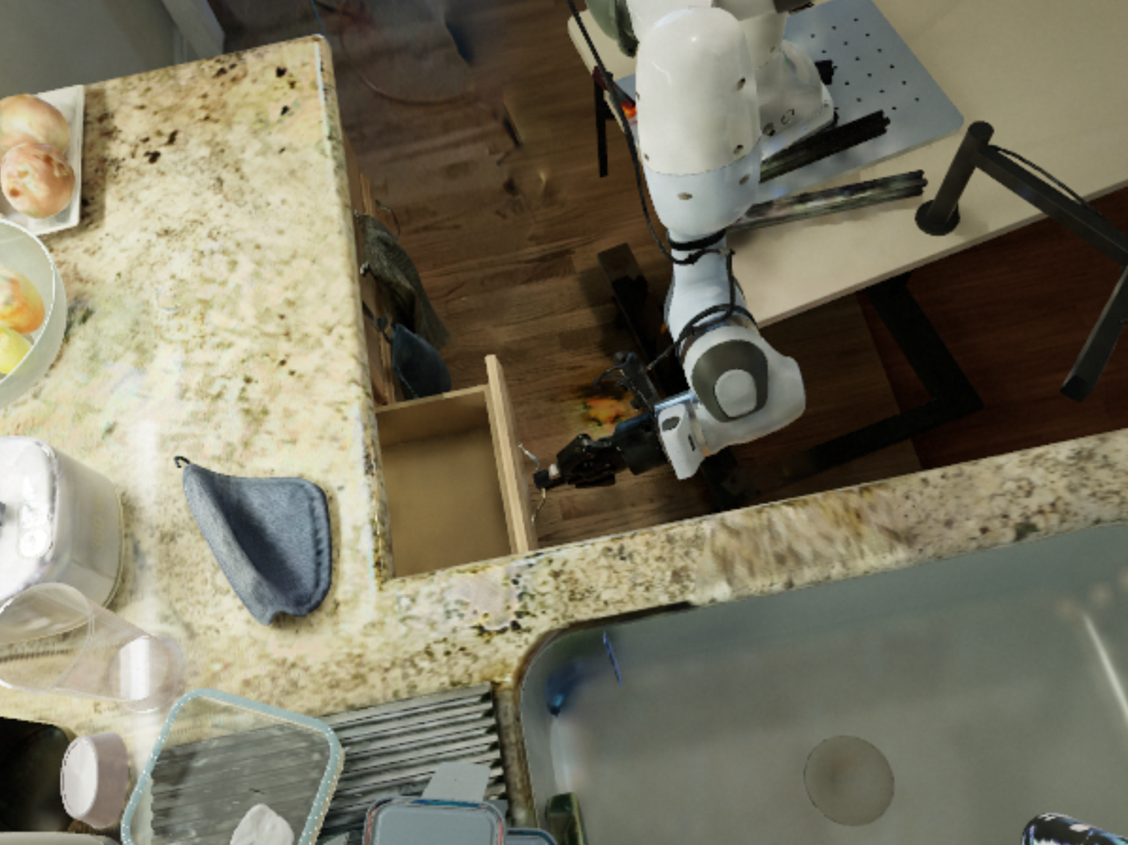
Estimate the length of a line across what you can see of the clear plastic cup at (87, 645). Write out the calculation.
Actual span ≈ 9.1 cm
Opposite edges: (74, 697), (99, 605)
Apparent span = √((99 − 74)² + (697 − 605)²) = 95 px
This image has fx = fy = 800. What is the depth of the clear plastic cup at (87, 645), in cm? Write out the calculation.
Depth = focal length × actual span / apparent span = 800 × 9.1 / 95 = 76.6 cm
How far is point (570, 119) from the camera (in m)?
2.311
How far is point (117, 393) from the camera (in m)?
1.034
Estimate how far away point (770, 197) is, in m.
1.184
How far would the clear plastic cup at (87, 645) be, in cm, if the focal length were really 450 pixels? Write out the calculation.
Depth = focal length × actual span / apparent span = 450 × 9.1 / 95 = 43.1 cm
